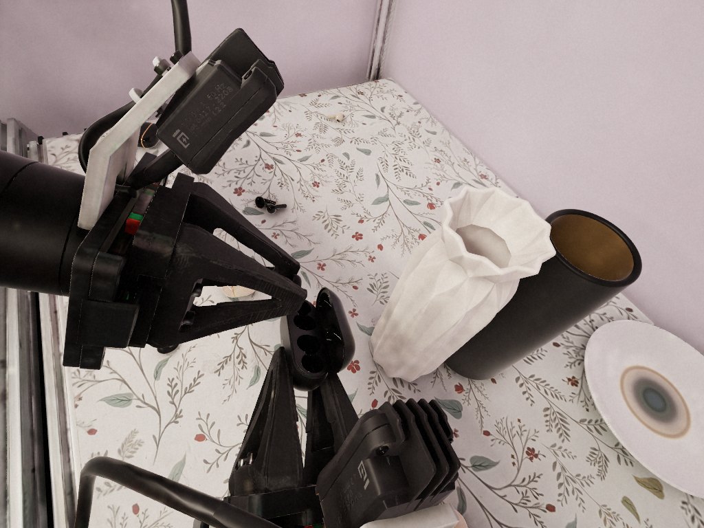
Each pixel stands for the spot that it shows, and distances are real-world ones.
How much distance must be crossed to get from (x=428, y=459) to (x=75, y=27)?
0.749 metres

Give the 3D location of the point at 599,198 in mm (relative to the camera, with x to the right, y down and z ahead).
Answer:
(375, -99, 470)

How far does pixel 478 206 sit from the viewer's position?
0.712ft

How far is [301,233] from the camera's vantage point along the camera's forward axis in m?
0.473

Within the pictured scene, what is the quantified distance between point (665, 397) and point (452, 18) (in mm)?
679

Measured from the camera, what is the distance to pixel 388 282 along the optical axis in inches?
17.43

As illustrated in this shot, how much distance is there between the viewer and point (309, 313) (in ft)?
0.717

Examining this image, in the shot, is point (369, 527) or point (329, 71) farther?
point (329, 71)

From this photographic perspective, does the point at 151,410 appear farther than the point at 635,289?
No

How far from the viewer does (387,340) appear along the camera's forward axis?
31.9 centimetres

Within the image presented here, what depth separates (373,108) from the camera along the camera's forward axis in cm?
68.2

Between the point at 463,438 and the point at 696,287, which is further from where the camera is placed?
the point at 696,287

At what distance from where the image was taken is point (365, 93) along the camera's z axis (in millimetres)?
713

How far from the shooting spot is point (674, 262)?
1.377 ft

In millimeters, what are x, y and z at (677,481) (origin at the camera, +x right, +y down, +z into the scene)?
(339, 227, 324)

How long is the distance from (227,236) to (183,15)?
35.3 cm

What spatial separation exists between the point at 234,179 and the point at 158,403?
13.56 inches
